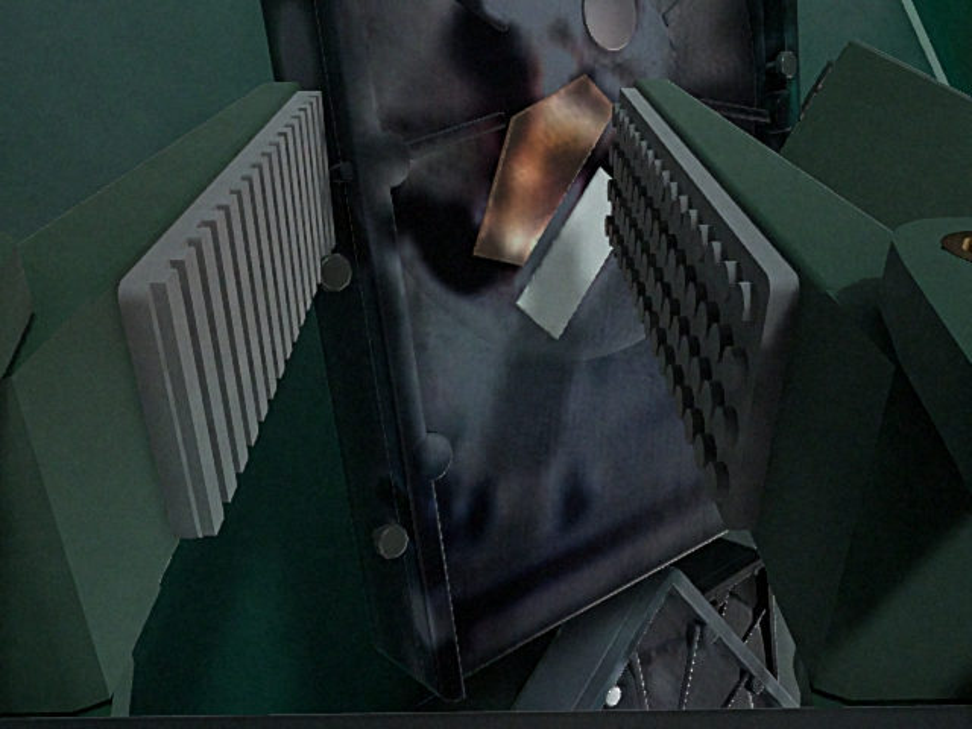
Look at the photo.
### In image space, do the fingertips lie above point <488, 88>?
no

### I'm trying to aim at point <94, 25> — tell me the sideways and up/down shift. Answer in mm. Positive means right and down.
[-75, -11]

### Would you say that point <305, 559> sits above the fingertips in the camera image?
no

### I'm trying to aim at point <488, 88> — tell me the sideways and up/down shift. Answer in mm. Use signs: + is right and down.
[3, -8]

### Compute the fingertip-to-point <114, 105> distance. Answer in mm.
96

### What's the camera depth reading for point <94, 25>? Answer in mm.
171

